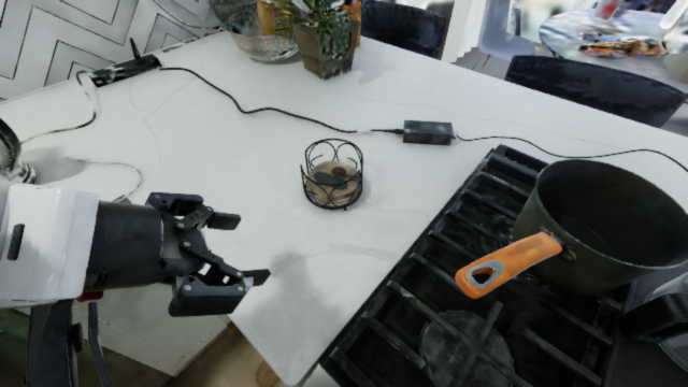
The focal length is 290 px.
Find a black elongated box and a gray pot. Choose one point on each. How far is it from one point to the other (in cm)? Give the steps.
Black elongated box: pixel (117, 74), depth ≈ 88.8 cm
Gray pot: pixel (578, 223), depth ≈ 47.4 cm
Difference across the image ≈ 115.3 cm
Depth difference = 88.8 - 47.4 = 41.4 cm
Total distance = √(difference across the image² + depth difference²) = √(115.3² + 41.4²) = 122.5 cm
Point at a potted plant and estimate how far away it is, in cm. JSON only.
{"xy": [326, 48], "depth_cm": 79.8}
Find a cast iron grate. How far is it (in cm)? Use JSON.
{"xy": [347, 342], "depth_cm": 38.1}
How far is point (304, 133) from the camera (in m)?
0.707
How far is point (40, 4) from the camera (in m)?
0.792
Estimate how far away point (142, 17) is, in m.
0.969
